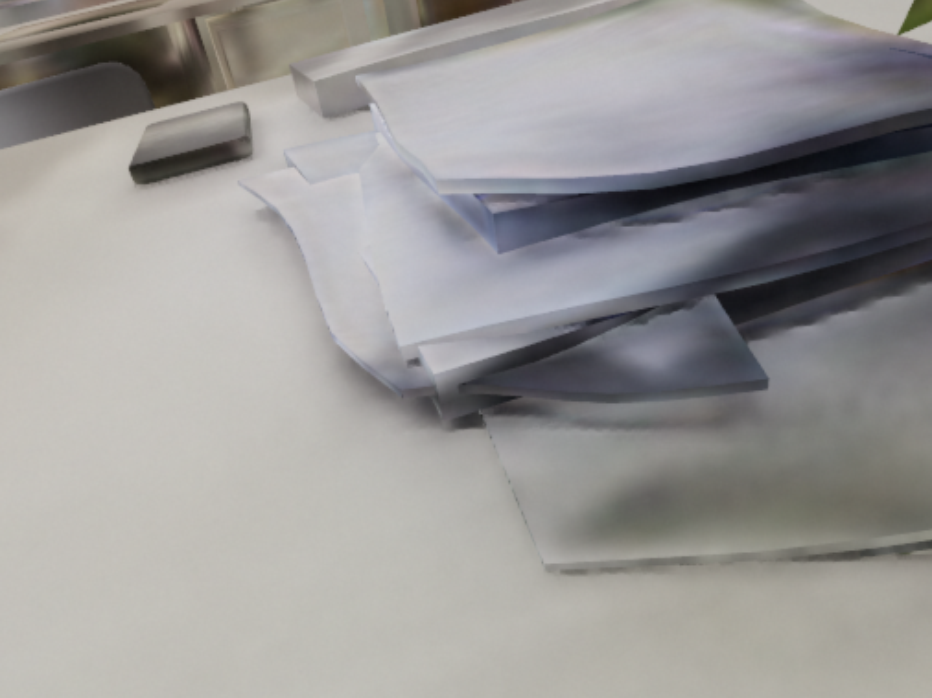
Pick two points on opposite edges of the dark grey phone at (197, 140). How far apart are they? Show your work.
True span ≈ 8.2 cm
Endpoints: (132, 157), (250, 128)
Span in pixels = sqrt((250 - 132)^2 + (157 - 128)^2) = 122 px
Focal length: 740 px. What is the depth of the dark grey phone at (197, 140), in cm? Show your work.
Depth = focal length * true span / span in pixels = 740 * 8.2 / 122 = 49.7 cm
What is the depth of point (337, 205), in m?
0.329
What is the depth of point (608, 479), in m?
0.178
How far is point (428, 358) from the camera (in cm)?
20.5
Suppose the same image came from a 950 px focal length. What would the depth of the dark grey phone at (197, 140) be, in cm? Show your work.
Depth = focal length * true span / span in pixels = 950 * 8.2 / 122 = 63.9 cm
